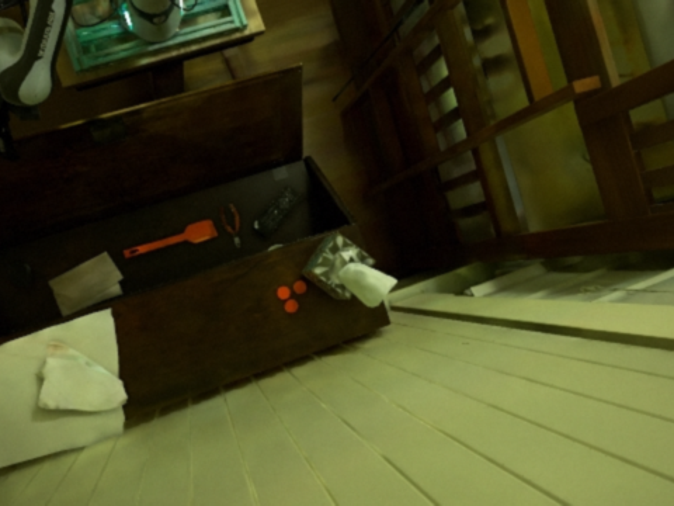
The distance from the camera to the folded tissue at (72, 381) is 1.28 metres.
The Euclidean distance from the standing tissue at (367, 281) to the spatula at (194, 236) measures 0.58 metres.
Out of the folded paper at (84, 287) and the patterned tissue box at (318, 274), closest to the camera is the patterned tissue box.
